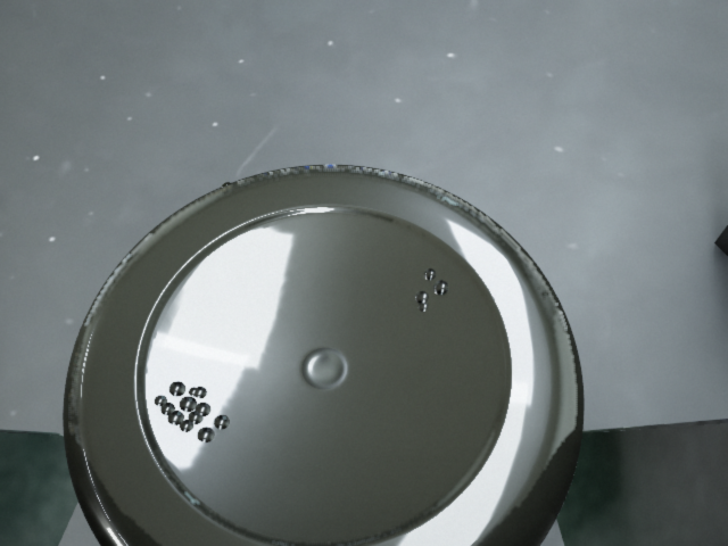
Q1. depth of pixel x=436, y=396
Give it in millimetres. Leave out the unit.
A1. 89

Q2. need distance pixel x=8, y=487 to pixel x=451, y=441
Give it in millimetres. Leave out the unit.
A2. 56

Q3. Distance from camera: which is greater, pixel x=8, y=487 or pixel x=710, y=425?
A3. pixel x=8, y=487

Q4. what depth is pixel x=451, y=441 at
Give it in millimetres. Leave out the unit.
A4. 85

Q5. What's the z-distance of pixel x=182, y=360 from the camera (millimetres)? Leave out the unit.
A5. 90

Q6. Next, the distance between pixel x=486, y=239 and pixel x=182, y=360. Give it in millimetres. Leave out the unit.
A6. 41

